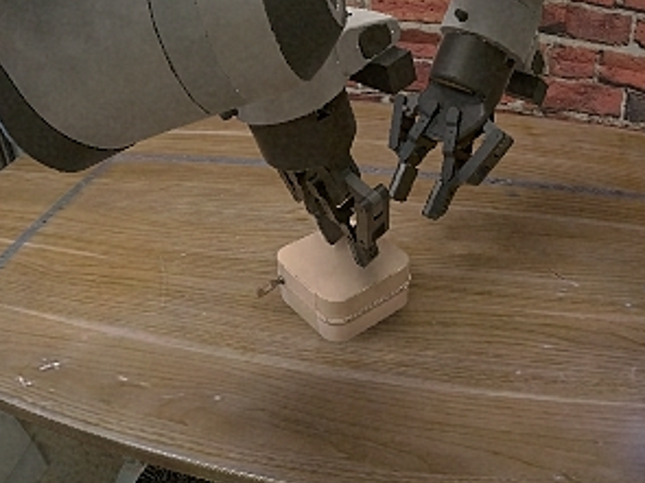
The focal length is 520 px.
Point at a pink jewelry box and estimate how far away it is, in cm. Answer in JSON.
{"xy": [326, 304], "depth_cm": 43.5}
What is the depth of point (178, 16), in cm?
18.1
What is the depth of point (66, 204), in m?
0.658
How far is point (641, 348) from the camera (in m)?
0.442
